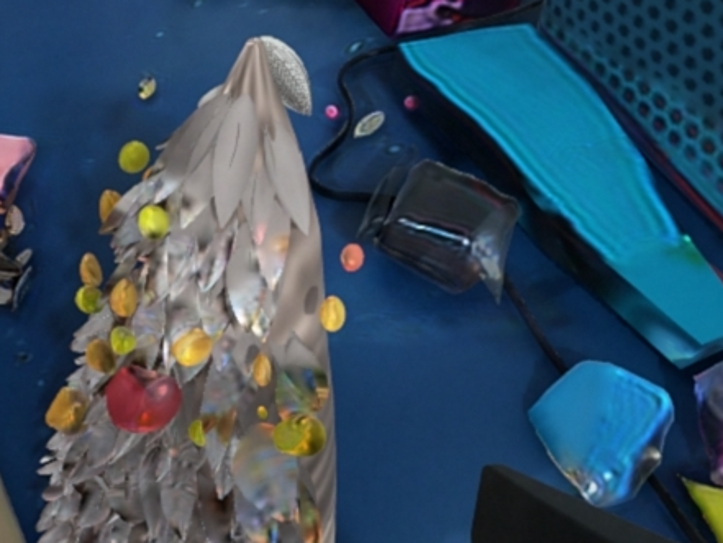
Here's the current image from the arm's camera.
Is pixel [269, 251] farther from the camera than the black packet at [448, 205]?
No.

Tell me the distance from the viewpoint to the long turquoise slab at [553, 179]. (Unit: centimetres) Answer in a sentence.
The z-distance from the camera to the long turquoise slab at [553, 179] is 39.6 cm.

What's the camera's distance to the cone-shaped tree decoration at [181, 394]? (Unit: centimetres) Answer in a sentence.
In this image, the depth of the cone-shaped tree decoration at [181, 394] is roughly 17.3 cm.

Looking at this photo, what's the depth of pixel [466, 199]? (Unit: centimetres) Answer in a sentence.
Measured from the camera, pixel [466, 199] is 36.7 cm away.

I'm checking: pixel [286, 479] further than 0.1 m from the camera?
Yes.

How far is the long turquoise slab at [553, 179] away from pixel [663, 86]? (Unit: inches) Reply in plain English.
Straight-line distance, the long turquoise slab at [553, 179] to pixel [663, 86]: 2.8 in.

